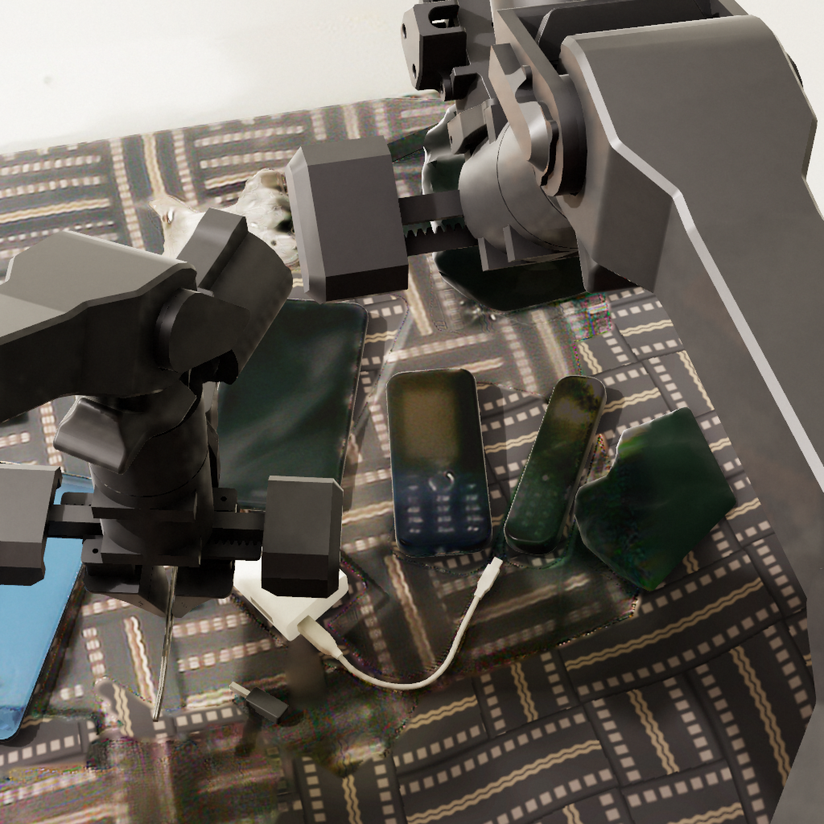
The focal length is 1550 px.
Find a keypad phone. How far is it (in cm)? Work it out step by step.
Pixel: (455, 466)
Opposite edges: (391, 466), (484, 458)
Size in the image = √((484 - 391)² + (466 - 458)²) = 93 px
True size ≈ 5.7 cm
Distance = focal length × true size / size in the image = 1550 × 5.7 / 93 = 95.0 cm
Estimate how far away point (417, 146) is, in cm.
112.9
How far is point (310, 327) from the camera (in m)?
1.014
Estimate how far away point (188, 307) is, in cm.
64.7
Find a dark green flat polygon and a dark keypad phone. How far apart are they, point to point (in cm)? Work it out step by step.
Dark green flat polygon: pixel (673, 481), depth ≈ 90.7 cm
Dark keypad phone: pixel (557, 447), depth ≈ 94.3 cm
Difference in the image plane ≈ 6.7 cm
Depth difference = 94.3 - 90.7 = 3.6 cm
Distance = √(difference in the image plane² + depth difference²) = √(6.7² + 3.6²) = 7.6 cm
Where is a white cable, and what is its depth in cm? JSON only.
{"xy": [315, 632], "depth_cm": 88.1}
